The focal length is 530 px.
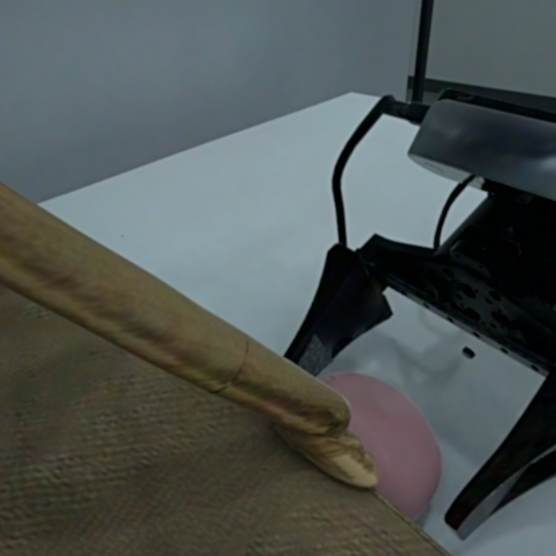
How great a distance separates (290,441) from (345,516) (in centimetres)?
2.5

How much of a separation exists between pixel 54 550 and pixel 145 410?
0.044 meters

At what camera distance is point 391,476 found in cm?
18.7

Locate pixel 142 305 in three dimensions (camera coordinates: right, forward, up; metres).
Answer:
(-0.026, 0.106, -0.006)

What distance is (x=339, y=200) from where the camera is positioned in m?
0.282

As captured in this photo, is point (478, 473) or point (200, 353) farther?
point (478, 473)

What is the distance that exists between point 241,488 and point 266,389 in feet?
0.133

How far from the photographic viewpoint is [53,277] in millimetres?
98

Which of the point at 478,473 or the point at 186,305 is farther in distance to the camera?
the point at 478,473

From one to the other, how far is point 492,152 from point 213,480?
14.3 centimetres

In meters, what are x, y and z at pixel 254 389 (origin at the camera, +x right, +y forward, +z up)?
(-0.005, 0.123, -0.026)

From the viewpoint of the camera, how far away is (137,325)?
0.106 meters

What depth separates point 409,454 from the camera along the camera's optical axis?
195 mm

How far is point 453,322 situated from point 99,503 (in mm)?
172

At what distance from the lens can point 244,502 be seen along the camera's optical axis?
14.5 cm

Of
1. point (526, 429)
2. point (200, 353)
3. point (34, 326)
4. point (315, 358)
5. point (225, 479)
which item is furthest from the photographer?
point (315, 358)

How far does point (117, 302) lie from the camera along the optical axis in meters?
0.103

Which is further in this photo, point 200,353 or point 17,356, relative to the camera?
point 17,356

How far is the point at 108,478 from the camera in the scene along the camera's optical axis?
0.155m

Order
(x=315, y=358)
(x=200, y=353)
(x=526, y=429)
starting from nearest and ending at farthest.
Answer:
(x=200, y=353) → (x=526, y=429) → (x=315, y=358)

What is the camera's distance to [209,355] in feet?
0.375

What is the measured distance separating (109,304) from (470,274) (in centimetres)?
16.7

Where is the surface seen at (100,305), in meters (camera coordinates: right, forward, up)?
(-0.033, 0.102, -0.005)
